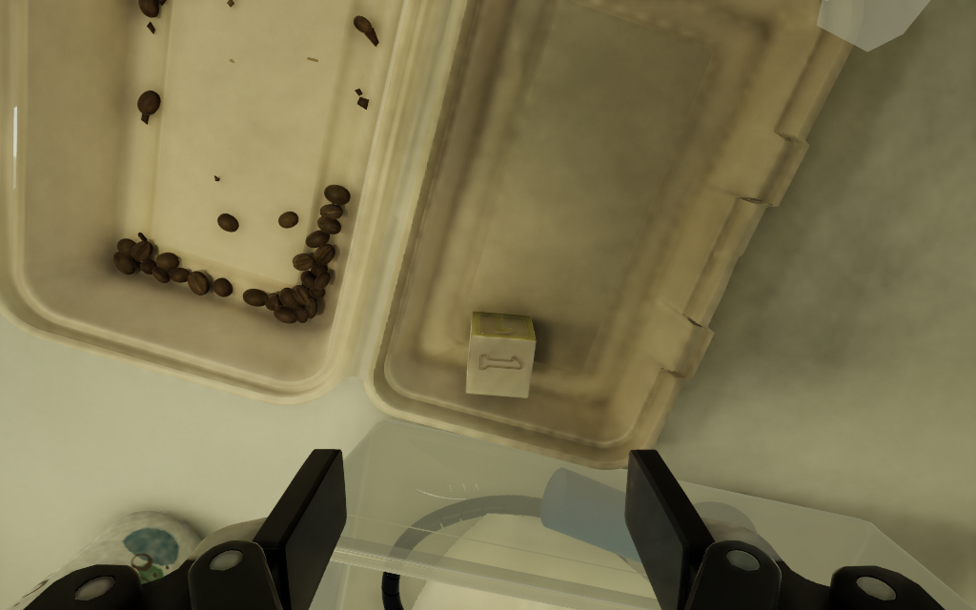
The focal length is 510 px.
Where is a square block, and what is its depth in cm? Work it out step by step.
Pixel: (489, 347)
Edge pixels: (498, 395), (505, 313)
Size in the image = √((505 − 498)² + (395 − 313)²) = 82 px
True size ≈ 4.0 cm
Depth = focal length × true size / size in the image = 510 × 4.0 / 82 = 24.9 cm
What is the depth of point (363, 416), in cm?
28.3
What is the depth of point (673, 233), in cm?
24.1
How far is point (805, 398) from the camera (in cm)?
27.3
